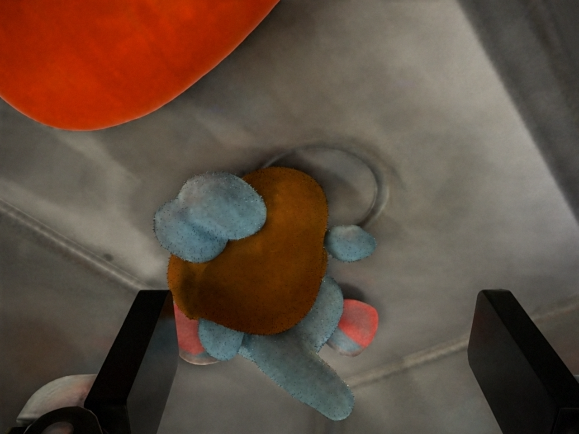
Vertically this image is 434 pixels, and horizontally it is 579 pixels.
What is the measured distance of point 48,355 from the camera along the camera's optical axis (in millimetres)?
138

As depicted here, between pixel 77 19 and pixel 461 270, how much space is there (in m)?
0.141

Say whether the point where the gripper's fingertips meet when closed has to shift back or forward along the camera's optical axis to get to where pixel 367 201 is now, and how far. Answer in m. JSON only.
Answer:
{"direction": "forward", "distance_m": 0.021}

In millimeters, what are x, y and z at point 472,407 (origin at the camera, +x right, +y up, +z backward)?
(71, -73, -190)

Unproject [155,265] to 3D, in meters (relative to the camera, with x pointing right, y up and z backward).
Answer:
(-0.044, -0.016, -0.163)

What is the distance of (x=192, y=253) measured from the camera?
4.49 inches

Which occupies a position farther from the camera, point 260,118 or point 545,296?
point 545,296

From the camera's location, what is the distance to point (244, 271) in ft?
0.390

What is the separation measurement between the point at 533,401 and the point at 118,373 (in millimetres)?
75

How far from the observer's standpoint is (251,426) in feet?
0.623

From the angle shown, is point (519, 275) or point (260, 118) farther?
point (519, 275)

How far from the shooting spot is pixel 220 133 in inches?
4.93

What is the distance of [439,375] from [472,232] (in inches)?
3.04

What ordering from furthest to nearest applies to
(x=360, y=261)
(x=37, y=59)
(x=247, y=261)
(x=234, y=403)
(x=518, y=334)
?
1. (x=234, y=403)
2. (x=360, y=261)
3. (x=247, y=261)
4. (x=518, y=334)
5. (x=37, y=59)

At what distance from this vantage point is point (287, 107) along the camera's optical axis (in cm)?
12.0

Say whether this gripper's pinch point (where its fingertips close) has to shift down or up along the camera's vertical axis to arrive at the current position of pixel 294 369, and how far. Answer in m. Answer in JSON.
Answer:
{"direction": "down", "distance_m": 0.020}

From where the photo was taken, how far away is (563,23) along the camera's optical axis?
0.100 m

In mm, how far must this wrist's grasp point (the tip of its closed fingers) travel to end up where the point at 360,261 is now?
41

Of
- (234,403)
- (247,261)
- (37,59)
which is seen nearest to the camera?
(37,59)

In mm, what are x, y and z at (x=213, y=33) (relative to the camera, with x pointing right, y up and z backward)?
(-12, 30, -81)

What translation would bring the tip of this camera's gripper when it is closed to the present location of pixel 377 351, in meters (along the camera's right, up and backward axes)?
(0.029, -0.037, -0.082)

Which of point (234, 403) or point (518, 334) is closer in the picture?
point (518, 334)

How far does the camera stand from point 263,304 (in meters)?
0.120

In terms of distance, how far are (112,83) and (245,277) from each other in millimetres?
56

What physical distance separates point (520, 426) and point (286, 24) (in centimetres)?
9.4

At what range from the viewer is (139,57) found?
0.078 m

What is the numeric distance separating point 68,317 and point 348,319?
9.0 cm
